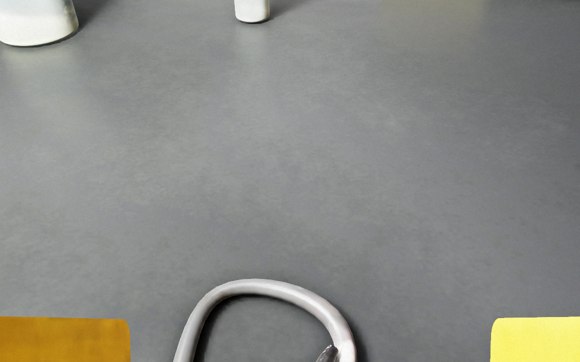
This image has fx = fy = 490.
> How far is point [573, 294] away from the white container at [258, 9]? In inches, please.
~9.4 inches
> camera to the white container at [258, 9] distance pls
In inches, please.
~12.1 inches
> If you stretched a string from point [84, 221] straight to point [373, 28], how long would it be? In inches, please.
~8.3 inches
